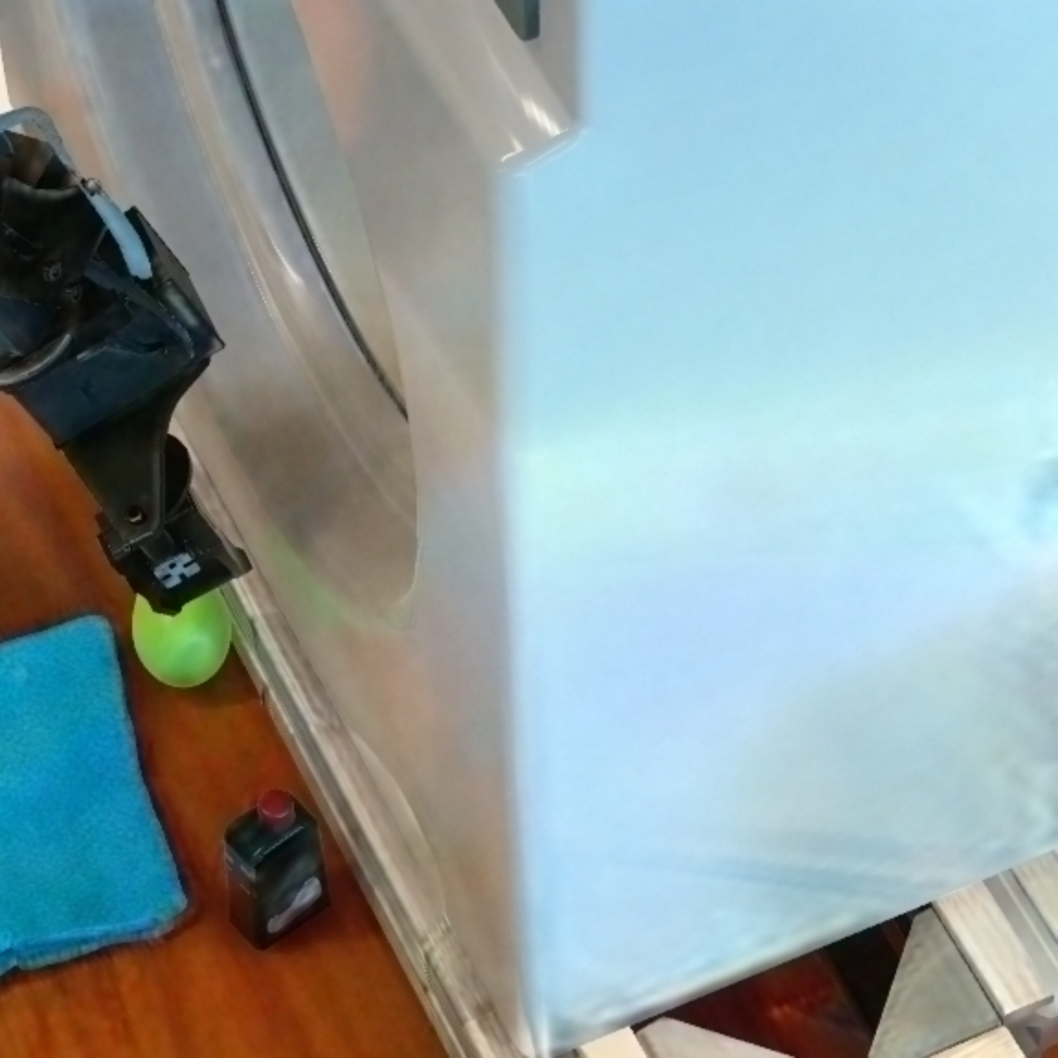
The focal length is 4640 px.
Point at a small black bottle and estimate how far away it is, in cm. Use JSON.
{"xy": [274, 869], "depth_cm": 123.7}
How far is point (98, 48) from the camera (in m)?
1.285
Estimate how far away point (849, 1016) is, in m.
1.239
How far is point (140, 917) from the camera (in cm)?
126.0
